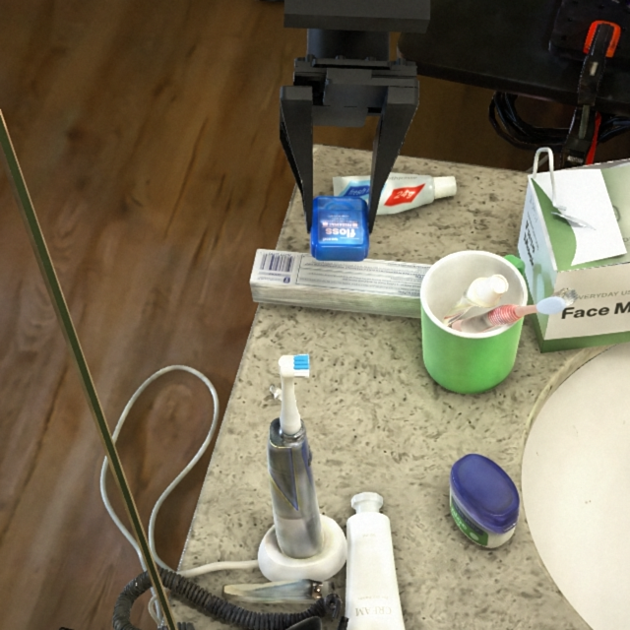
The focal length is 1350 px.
Quick check: how far is the blue floss box at (334, 238) from the electric toothbrush at (288, 482)? Answer: 0.19 m
Please report the distance between the lens and the blue floss box at (334, 238). Answer: 0.94 m
How far off is the electric toothbrush at (288, 482) from whoever took this picture? Answer: 0.83 m
I want to know how far the white tube at (368, 535) is from the camera. Answer: 0.92 m
2.2 m — is pixel (576, 464) closer than that to the camera? Reply YES or NO. Answer: YES
